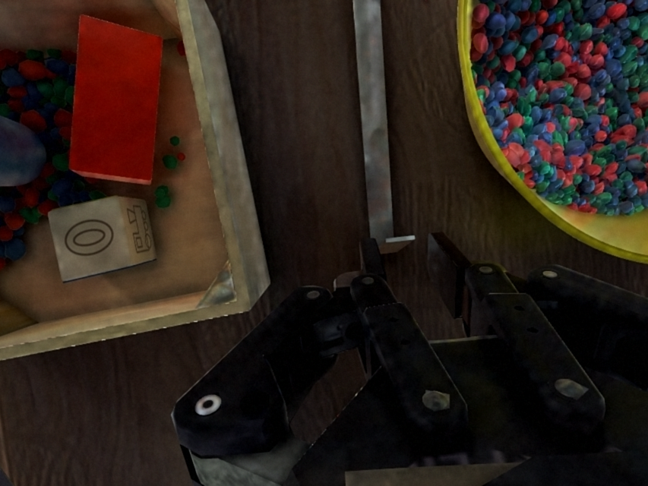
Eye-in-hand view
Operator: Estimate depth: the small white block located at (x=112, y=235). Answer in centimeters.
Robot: 15.9 cm.
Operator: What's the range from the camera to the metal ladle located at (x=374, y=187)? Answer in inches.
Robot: Around 7.6 in.
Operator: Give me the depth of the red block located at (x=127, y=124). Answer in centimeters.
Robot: It's about 15.7 cm away.
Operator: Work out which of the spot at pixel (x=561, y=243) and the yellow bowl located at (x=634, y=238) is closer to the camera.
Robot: The yellow bowl located at (x=634, y=238) sits closer.
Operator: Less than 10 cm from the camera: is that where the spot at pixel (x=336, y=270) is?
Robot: Nope.
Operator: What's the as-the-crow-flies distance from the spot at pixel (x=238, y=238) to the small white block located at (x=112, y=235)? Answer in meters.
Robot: 0.060 m
